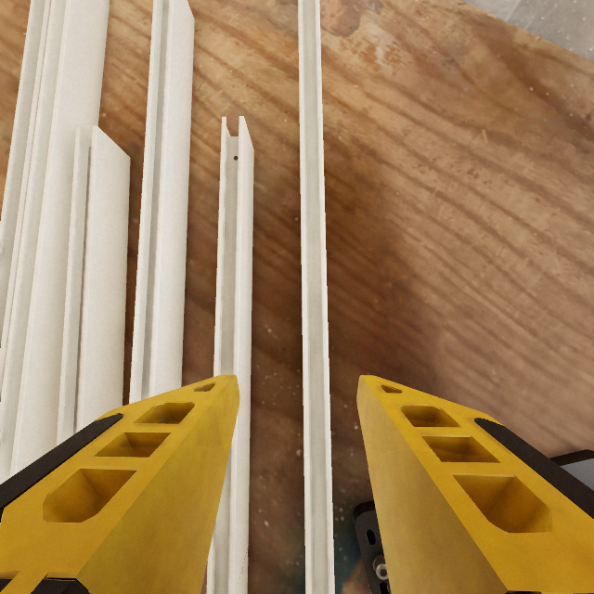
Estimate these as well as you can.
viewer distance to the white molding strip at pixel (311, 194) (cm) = 20.5
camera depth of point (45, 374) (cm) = 19.9
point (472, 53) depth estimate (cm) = 24.6
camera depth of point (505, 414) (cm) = 20.5
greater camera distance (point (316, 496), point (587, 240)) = point (587, 240)
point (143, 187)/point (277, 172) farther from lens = point (277, 172)
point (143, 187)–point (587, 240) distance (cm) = 37.9
